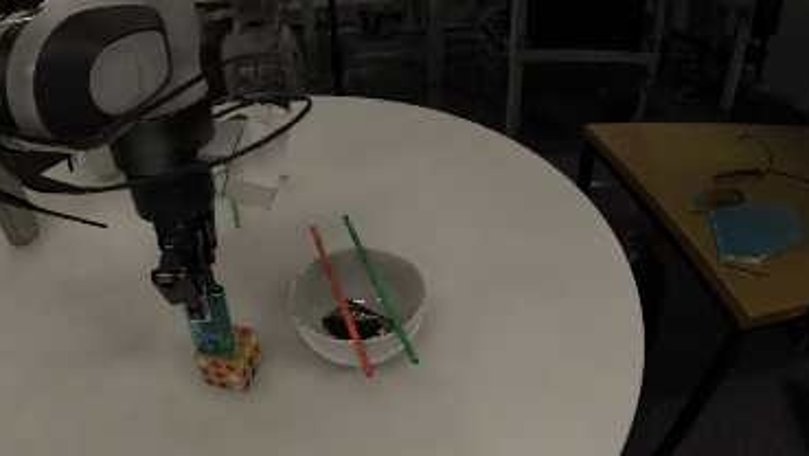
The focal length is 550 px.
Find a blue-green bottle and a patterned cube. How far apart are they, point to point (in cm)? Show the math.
Blue-green bottle: at (220, 347), depth ≈ 55.8 cm
Patterned cube: at (222, 371), depth ≈ 58.5 cm
Difference across the image ≈ 3.2 cm
Depth difference = 58.5 - 55.8 = 2.7 cm
Total distance = sqrt(difference across the image^2 + depth difference^2) = sqrt(3.2^2 + 2.7^2) = 4.2 cm
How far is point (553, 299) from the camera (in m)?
0.673
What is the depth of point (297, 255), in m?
0.788
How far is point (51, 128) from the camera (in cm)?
27.6
